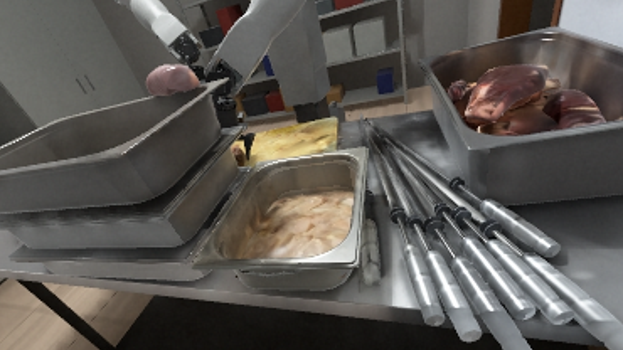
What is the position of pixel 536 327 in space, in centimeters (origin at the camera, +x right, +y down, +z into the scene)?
(27.6, 18.9, 36.1)

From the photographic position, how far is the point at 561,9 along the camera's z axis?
1102 mm

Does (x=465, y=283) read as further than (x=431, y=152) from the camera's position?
No

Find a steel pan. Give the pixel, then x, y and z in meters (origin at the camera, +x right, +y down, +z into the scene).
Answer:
[46,157], at (-0.660, -0.042, 0.722)

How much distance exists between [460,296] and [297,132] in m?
0.758

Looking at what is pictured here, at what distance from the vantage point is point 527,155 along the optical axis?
46.1 centimetres

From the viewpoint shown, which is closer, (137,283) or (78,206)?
(78,206)

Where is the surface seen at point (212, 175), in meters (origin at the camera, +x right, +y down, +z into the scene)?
(-0.192, 0.004, 0.572)

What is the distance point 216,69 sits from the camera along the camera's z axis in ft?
2.490

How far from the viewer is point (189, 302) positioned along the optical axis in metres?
1.265

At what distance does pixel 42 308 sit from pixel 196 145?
2191 millimetres

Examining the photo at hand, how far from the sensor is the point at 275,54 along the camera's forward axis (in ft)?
3.983

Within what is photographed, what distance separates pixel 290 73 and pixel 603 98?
0.936 metres

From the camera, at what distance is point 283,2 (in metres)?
0.726

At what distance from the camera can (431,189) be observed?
0.599 metres

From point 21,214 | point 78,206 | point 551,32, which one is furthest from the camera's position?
point 551,32

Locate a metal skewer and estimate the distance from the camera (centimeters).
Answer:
(585, 312), 33.3 centimeters

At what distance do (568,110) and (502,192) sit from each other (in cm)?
28.4

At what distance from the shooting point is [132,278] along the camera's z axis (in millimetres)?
595
